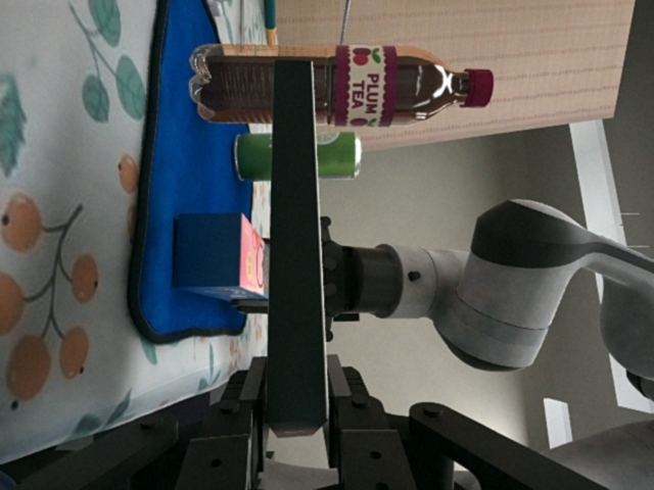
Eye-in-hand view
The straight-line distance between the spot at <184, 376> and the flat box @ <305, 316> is 222 millimetres.
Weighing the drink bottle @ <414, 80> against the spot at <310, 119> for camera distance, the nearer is the spot at <310, 119>.
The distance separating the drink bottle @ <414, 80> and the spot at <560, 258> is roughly 207 millimetres.
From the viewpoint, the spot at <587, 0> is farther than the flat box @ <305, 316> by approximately 975 millimetres.
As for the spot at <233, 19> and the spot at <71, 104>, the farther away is the spot at <233, 19>.
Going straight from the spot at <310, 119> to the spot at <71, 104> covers 107 millimetres.
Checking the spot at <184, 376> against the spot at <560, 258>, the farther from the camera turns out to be the spot at <560, 258>.
